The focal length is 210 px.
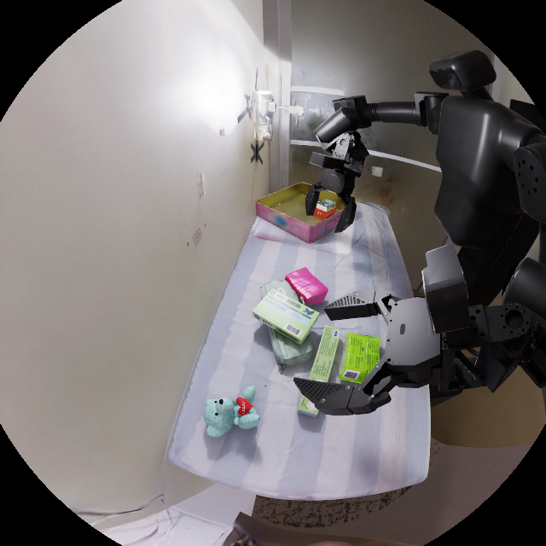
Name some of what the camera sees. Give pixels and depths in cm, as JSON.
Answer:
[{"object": "pink zip pouch", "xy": [299, 281], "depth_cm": 52.5}, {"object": "mint pencil case", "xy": [294, 354], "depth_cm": 40.4}, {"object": "teal plush bear", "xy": [216, 422], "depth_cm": 29.0}, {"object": "long green carton", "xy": [331, 341], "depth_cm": 42.0}, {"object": "green flat medicine box", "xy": [273, 308], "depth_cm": 45.3}]

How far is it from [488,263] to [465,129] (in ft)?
1.148

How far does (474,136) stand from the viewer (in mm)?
219

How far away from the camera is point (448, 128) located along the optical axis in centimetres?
30.2

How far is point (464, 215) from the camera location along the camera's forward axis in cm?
33.7

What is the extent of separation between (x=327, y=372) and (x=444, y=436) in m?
1.149

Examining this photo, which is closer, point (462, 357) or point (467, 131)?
point (462, 357)

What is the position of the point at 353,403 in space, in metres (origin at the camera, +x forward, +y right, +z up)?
(0.162, 0.074, -0.120)

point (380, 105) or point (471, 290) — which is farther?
point (380, 105)

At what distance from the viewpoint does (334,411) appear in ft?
0.572

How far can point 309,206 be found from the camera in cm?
61.6

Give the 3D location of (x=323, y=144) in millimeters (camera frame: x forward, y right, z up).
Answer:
(500, 138, 348)

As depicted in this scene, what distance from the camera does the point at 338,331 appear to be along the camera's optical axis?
0.437m

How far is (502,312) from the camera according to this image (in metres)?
0.104

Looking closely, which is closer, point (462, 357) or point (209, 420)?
point (462, 357)

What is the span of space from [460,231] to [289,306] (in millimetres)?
449

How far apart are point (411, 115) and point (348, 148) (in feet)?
1.066

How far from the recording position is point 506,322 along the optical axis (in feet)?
0.323
